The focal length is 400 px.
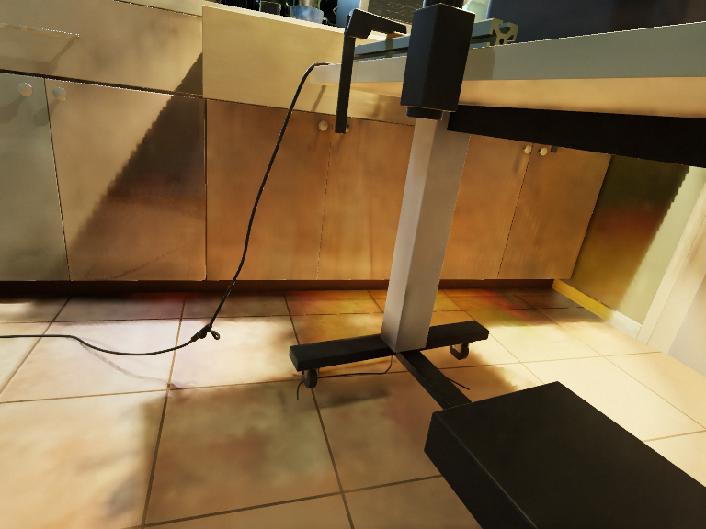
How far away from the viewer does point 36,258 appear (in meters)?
1.220

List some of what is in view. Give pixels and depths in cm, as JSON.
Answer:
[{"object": "door", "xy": [569, 192], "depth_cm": 171.8}]

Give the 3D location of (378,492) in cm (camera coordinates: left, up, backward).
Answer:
(-5.0, -45.6, -80.6)

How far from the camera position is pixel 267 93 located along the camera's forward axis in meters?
1.021

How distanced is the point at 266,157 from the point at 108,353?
72.5 centimetres

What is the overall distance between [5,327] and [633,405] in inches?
72.05

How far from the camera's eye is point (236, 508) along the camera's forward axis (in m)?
0.738

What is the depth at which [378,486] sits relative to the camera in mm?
820

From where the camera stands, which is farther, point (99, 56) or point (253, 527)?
point (99, 56)

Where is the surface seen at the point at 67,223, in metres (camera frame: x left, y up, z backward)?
(0.855, 0.123, -1.209)

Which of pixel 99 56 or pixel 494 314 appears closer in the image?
pixel 99 56

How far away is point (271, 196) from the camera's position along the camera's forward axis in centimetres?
135.8

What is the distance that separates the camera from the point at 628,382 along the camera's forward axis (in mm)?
1299

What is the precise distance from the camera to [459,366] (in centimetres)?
125.7

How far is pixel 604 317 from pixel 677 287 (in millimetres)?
322

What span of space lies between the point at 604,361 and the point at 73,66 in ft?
6.124

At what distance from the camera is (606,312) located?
172.5cm

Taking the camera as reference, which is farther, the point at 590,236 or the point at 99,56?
the point at 590,236
